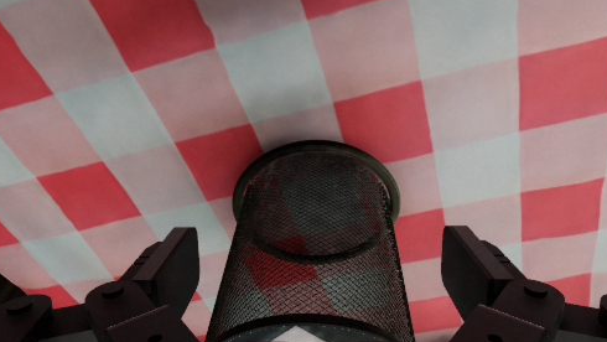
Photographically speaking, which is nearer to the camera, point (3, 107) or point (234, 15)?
point (234, 15)

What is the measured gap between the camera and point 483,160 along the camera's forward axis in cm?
20.8

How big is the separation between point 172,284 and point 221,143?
0.095 m

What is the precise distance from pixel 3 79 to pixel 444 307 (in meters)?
0.285

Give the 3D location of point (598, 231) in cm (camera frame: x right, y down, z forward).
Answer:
(16.7, 3.3, 23.7)

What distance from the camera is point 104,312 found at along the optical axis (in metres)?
0.095

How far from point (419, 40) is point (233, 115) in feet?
0.296

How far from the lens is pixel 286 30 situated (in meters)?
0.168

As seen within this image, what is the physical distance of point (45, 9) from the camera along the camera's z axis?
16.4 cm

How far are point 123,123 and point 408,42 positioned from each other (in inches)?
5.40

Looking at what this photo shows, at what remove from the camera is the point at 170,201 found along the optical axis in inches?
9.07

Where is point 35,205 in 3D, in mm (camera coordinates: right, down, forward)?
(-148, 18, 232)

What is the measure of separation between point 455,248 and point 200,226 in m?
0.153

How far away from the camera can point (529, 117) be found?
0.628ft

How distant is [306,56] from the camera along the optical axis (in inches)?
6.90

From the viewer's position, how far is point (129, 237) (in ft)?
0.813

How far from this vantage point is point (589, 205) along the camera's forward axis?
0.225 m

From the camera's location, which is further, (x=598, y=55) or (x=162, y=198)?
(x=162, y=198)

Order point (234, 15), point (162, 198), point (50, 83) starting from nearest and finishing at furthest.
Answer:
point (234, 15), point (50, 83), point (162, 198)

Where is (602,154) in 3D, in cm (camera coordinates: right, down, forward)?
(14.7, -0.9, 20.2)

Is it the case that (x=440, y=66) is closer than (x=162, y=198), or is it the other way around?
(x=440, y=66)

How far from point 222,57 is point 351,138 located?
7.2cm

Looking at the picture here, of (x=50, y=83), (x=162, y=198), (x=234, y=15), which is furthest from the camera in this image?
(x=162, y=198)
